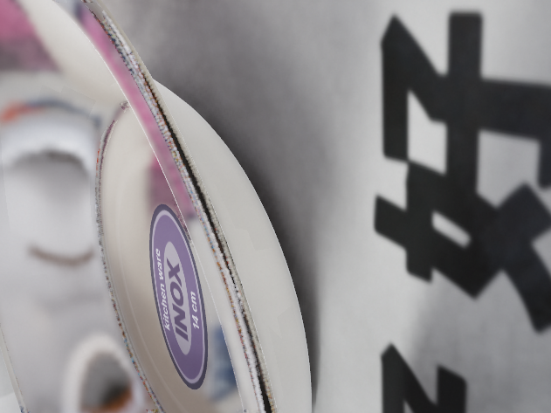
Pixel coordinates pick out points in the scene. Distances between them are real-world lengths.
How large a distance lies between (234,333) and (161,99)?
2.9 centimetres

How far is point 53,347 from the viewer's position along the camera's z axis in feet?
0.649

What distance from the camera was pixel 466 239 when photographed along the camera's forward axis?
0.088 m

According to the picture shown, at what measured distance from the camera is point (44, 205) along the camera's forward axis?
18.9 centimetres

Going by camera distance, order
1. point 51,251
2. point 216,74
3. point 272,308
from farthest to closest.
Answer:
point 51,251
point 216,74
point 272,308

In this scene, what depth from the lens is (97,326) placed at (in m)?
0.197

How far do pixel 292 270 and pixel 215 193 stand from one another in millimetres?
25

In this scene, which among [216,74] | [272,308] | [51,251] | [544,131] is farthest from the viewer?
[51,251]

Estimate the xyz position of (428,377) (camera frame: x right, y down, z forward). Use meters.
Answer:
(0.021, 0.024, 0.100)

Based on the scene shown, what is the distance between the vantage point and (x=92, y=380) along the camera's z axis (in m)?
0.195

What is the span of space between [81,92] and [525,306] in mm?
112

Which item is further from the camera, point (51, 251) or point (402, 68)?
point (51, 251)

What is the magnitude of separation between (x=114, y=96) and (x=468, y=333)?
0.322ft

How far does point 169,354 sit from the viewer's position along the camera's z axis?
16.8 cm

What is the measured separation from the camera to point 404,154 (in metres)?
0.093

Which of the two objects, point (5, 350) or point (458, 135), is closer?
point (458, 135)

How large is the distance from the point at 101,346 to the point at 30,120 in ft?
0.212

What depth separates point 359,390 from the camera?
0.114m

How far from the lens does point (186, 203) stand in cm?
8.5

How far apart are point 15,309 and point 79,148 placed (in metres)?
0.054

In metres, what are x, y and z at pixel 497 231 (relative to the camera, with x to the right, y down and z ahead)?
(0.026, 0.003, 0.084)

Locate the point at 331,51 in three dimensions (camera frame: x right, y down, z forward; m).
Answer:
(0.008, -0.022, 0.100)
